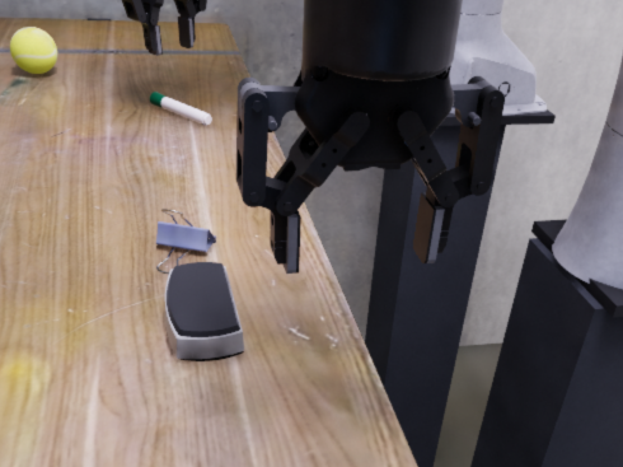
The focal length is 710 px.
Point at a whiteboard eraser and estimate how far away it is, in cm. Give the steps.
Position in the image: (197, 297)
Edges: (165, 321), (234, 303)
Size in pixels = √((234 - 165)² + (321 - 303)²) = 71 px
Physical size ≈ 5.7 cm
Distance = focal length · physical size / size in pixels = 710 · 5.7 / 71 = 57.0 cm
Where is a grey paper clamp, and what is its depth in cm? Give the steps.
Position in the image: (191, 241)
Edges: (156, 241), (216, 241)
Size in pixels = 216 - 156 = 60 px
Physical size ≈ 5.8 cm
Distance = focal length · physical size / size in pixels = 710 · 5.8 / 60 = 68.6 cm
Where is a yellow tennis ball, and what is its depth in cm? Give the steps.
Position in the image: (26, 43)
Edges: (33, 27), (33, 73)
Size in pixels = 73 - 27 = 46 px
Physical size ≈ 6.5 cm
Distance = focal length · physical size / size in pixels = 710 · 6.5 / 46 = 100.3 cm
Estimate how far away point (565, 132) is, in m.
1.746
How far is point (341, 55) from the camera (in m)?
0.323
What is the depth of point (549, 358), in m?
0.767
